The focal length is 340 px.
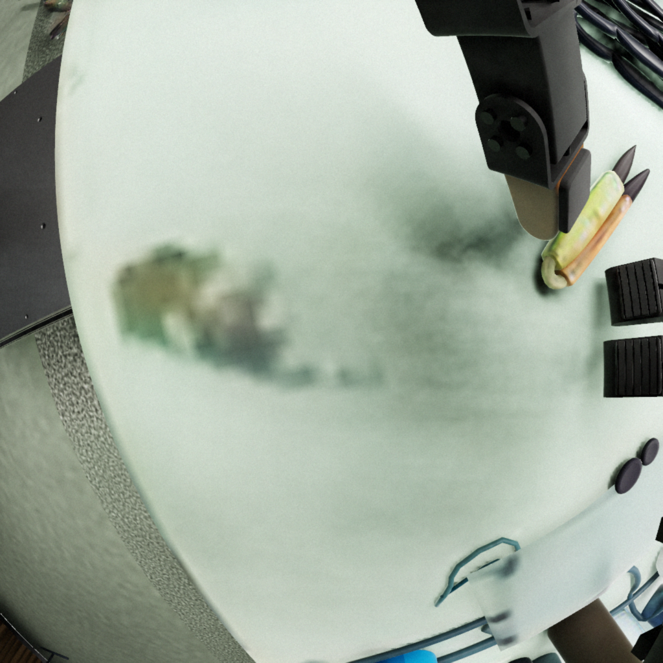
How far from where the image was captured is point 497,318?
4.54 inches

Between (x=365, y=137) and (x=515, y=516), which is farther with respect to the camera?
(x=515, y=516)

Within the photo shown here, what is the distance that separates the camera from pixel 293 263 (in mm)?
110

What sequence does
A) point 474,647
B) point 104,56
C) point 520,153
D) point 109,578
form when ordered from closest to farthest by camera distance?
point 520,153
point 104,56
point 474,647
point 109,578

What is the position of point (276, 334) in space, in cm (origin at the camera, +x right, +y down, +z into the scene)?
(-1.8, 0.1, 11.3)

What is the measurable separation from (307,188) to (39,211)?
1.982 feet

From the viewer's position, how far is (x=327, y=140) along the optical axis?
0.10 m

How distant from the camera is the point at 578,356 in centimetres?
11.9

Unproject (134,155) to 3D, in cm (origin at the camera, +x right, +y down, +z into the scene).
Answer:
(-7.4, -6.7, 10.1)

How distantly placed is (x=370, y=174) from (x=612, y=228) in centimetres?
10.3

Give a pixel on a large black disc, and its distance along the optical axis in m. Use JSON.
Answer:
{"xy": [632, 471], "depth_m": 0.125}

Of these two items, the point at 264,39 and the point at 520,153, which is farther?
the point at 264,39

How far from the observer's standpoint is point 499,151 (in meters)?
0.07

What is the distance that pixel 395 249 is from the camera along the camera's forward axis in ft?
0.36

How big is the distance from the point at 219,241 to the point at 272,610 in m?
0.18

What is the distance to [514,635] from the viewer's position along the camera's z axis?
136mm

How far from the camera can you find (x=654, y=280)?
0.276 feet

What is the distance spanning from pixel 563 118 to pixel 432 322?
7.8 cm
